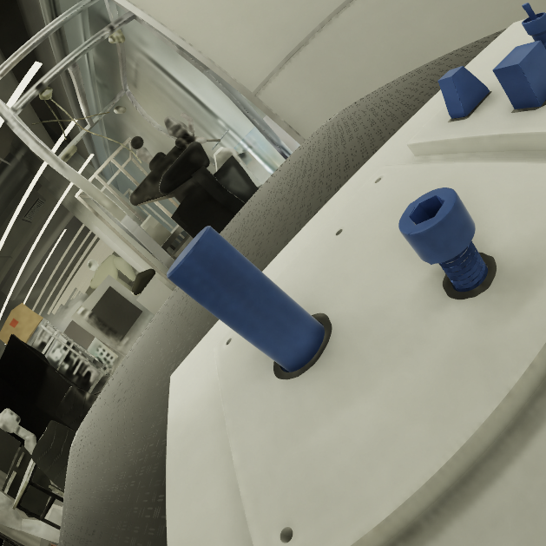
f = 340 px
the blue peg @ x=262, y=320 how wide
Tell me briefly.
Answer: Something like 0.015 meters.
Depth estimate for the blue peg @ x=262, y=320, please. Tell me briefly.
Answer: The blue peg @ x=262, y=320 sits about 0.080 meters away.
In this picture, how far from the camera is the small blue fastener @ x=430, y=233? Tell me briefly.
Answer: Approximately 0.054 meters.
